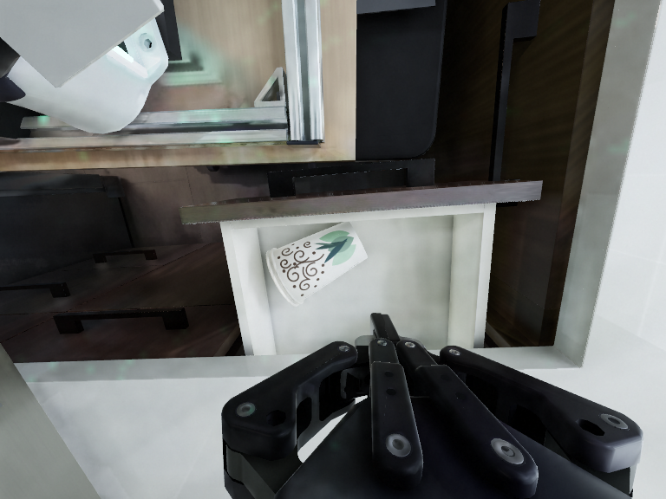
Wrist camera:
<question>Guess how far the white patterned paper cup at (317,264) is from the lens.</question>
<answer>approximately 32.4cm</answer>
<question>What's the range from the camera to the point at (662,259)?</question>
<answer>approximately 22.7cm</answer>
<question>what is distance between the white patterned paper cup at (317,264) and the point at (662,259)</question>
<answer>approximately 32.9cm</answer>
<question>how far away is the point at (52,175) from the camera in this shot</question>
<answer>approximately 84.1cm</answer>
<question>Does the point at (399,126) appear deeper in the image than the point at (210,406)?</question>
<answer>yes</answer>
<question>If you stretched a string from the point at (421,224) straight to the point at (52,175), how long would it be?</question>
<answer>approximately 117.9cm</answer>
<question>How far from the camera would you say the point at (421,224) is?</question>
<answer>approximately 37.7cm</answer>
